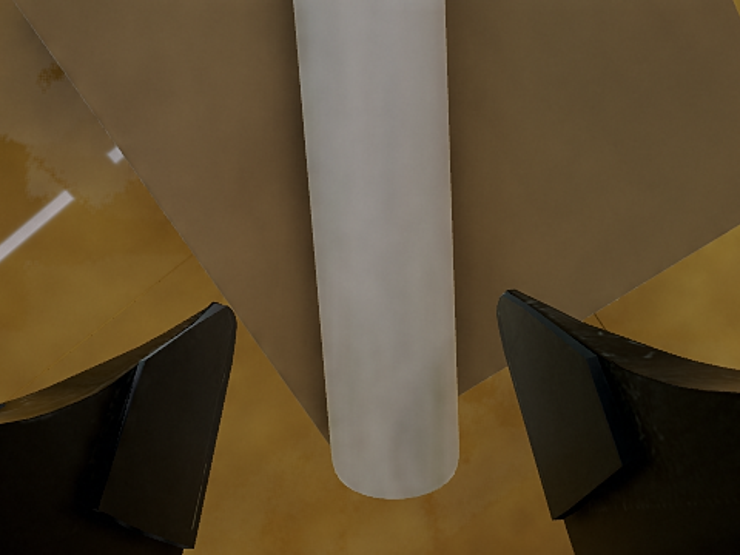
In the real scene, the point at column 503, row 255 and the white roll @ column 400, row 207 are separated by nine centimetres, point to point.
The camera sees the point at column 603, row 161 at a depth of twenty-three centimetres.
In this image, the depth of the point at column 398, row 57 is roughly sixteen centimetres.
From the viewpoint of this photo, the white roll @ column 400, row 207 is seventeen centimetres away.
When the point at column 503, row 255 and the point at column 597, row 528 are compared by distance to the camera, the closer is the point at column 597, row 528.
The vector from the point at column 603, row 161 to the point at column 398, row 57 has a length of thirteen centimetres.
The point at column 119, row 145 sits twenty-two centimetres from the camera.
